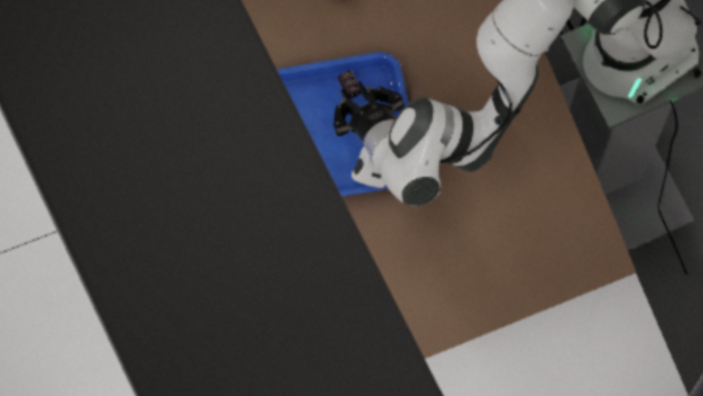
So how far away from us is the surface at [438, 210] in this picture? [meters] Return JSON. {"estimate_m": 4.5}
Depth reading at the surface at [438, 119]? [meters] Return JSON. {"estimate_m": 4.2}
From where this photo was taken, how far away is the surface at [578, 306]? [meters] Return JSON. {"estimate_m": 4.4}
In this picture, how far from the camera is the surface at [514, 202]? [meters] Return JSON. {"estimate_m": 4.5}
